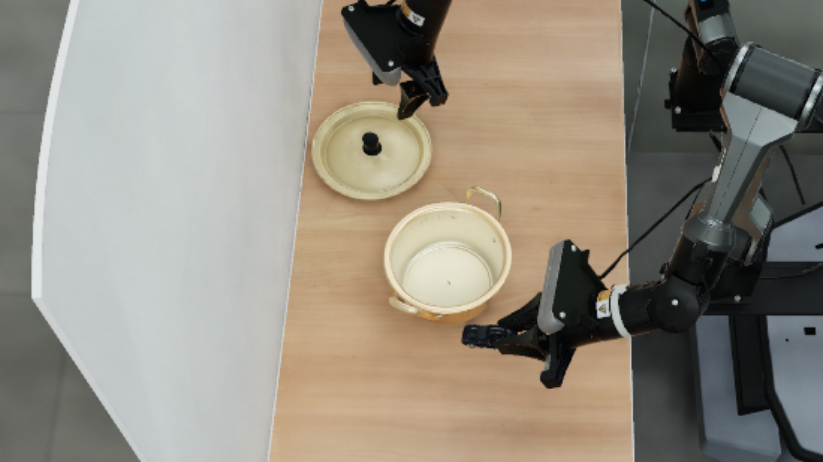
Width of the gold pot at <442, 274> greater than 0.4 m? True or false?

false

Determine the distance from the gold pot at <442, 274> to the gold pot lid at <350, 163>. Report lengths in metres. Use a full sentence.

Measured point to point, the gold pot at <442, 274> and the gold pot lid at <350, 163> are 0.21 m apart.

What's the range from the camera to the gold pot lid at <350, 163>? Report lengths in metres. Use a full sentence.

Seen from the camera, the gold pot lid at <350, 163> lies at a depth of 1.69 m.

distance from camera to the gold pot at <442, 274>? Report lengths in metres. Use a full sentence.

The z-distance from the camera to the gold pot at <442, 274> is 1.63 m.

